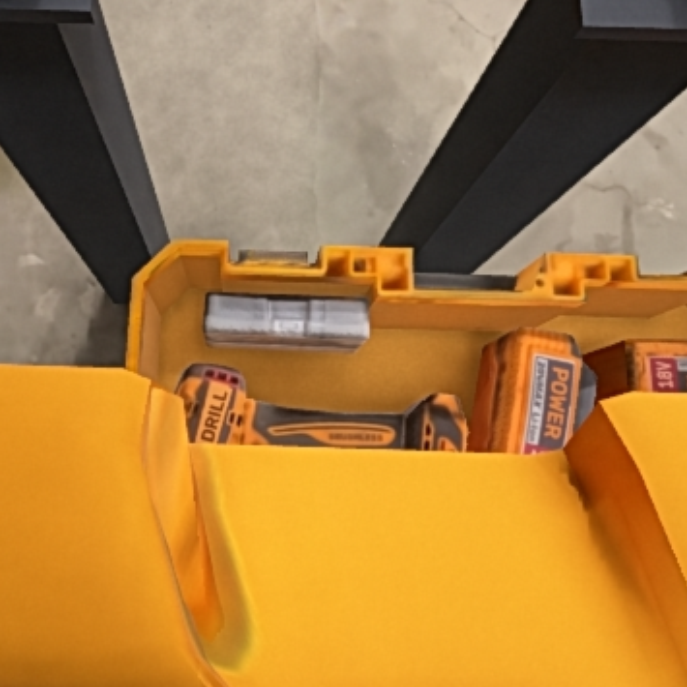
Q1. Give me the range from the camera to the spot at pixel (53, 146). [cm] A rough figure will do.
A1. 62 centimeters

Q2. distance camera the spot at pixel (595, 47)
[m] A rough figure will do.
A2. 0.57 meters

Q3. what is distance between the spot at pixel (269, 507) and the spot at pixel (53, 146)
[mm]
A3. 703 millimeters

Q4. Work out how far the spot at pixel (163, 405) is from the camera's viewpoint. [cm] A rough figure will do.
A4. 7 centimeters

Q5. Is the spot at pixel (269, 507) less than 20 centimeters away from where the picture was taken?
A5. yes

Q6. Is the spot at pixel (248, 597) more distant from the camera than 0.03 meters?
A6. yes

